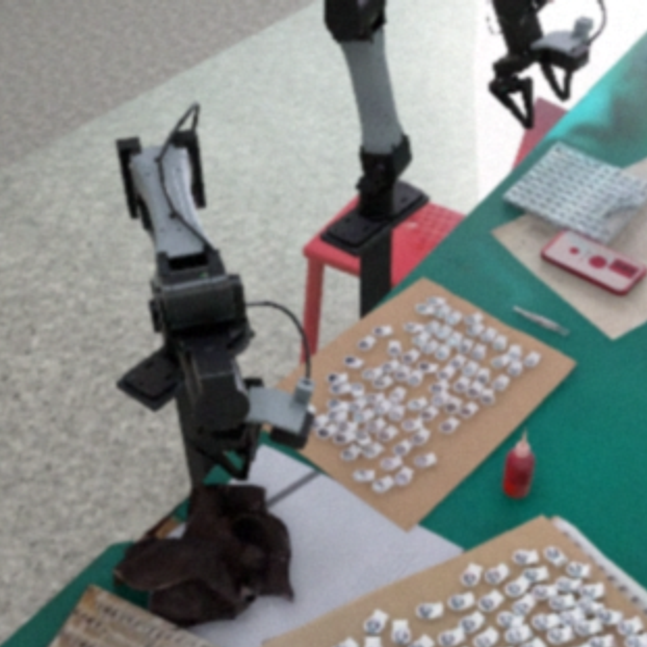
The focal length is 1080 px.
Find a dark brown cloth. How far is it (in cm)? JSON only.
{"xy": [215, 548], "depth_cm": 132.7}
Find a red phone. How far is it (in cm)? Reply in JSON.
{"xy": [568, 252], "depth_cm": 180.1}
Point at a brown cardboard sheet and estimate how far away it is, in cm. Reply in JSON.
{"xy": [404, 502], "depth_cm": 145.0}
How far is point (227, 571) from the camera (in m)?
1.32
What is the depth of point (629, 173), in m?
1.94
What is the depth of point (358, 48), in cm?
164.2
